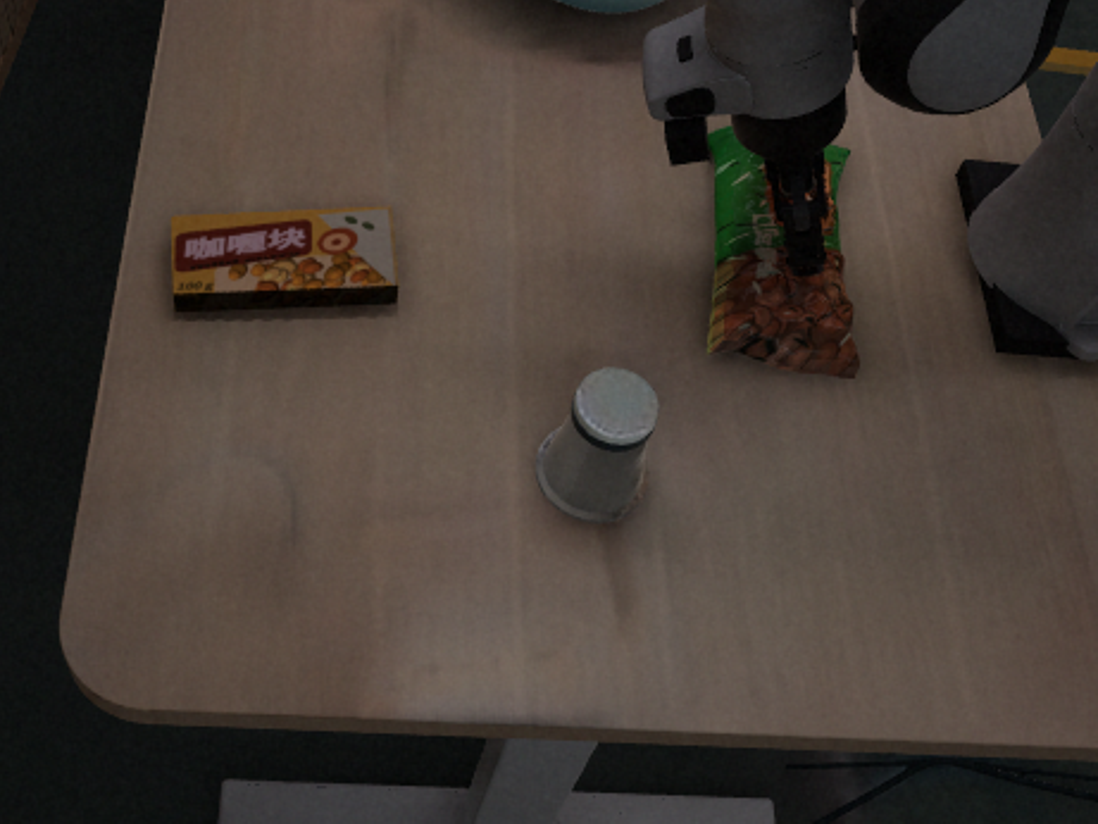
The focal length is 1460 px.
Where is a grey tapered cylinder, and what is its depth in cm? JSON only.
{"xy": [591, 482], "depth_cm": 91.6}
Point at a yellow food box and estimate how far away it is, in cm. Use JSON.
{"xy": [246, 246], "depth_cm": 100.1}
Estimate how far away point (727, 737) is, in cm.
87.9
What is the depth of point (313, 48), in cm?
114.5
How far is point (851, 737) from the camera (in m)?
0.881
